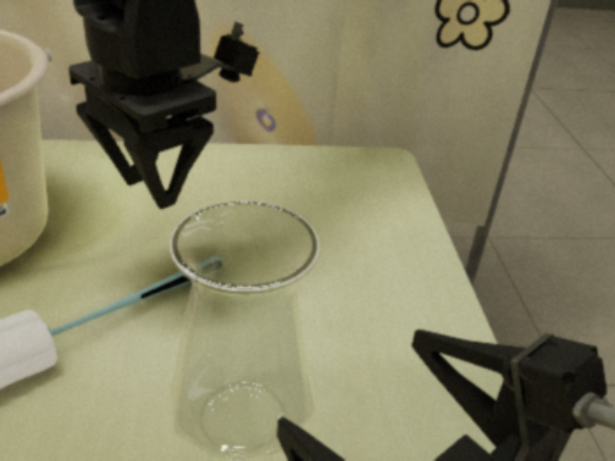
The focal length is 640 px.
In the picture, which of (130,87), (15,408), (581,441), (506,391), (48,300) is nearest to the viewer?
(506,391)

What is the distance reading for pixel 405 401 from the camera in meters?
0.524

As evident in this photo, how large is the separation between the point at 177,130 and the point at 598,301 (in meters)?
1.633

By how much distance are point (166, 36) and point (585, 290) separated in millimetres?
1687

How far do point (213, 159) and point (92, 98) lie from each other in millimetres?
345

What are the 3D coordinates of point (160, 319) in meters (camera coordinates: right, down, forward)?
(-0.132, 0.080, 0.581)

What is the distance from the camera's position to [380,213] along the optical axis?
2.438 feet

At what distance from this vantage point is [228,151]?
83.3cm

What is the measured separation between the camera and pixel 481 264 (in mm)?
1889

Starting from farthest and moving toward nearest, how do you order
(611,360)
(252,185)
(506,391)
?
(611,360) → (252,185) → (506,391)

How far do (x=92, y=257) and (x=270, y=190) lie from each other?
0.221m

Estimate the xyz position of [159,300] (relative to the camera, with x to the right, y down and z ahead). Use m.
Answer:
(-0.138, 0.065, 0.600)

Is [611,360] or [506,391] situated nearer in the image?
[506,391]

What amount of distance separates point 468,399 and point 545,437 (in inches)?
4.29

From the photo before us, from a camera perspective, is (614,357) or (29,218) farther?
(614,357)

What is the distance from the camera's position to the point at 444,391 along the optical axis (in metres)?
0.535

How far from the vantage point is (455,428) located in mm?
505

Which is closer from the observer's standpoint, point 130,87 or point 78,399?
point 130,87

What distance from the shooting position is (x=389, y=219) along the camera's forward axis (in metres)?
0.735

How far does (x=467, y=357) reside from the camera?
35.0 centimetres

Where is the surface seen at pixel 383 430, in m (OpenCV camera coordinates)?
(0.060, 0.157, 0.499)

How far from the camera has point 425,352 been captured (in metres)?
0.375

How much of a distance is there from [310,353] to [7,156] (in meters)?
0.311
